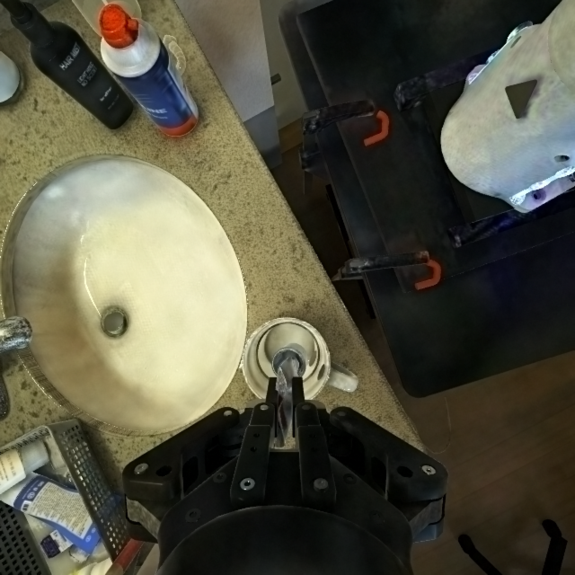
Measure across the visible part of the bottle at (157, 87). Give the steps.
Physical size: about 13.0 cm
Edge pixels: (129, 45), (187, 133)
Apparent size = sqrt((187 - 129)^2 + (133 - 45)^2) = 105 px
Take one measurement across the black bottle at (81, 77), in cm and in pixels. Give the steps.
Physical size: about 5.6 cm
Edge pixels: (67, 94), (98, 58)
Apparent size = sqrt((98 - 67)^2 + (94 - 58)^2) = 48 px
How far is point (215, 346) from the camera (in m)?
0.535
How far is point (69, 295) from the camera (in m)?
0.557
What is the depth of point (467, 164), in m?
0.344
